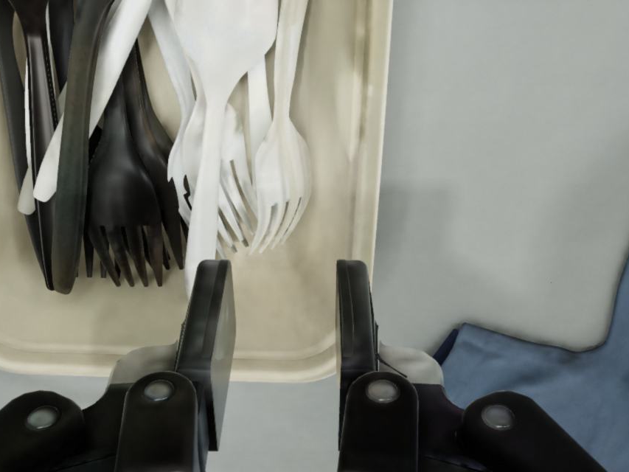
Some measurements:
(1) Give the range difference of point (x=29, y=220) relative to the white plastic spoon seen at (x=217, y=24).
1) 0.9 inches
2) 3.4 inches
3) 1.7 inches
Solution: 3) 1.7 inches
(2) am i right that point (x=43, y=40) is further from camera than point (x=174, y=133)
1) Yes
2) No
Solution: 2) No
(3) Would you say the white plastic fork seen at (x=276, y=172) lies more than 8 inches from where the camera is?
1) No
2) Yes
Solution: 2) Yes
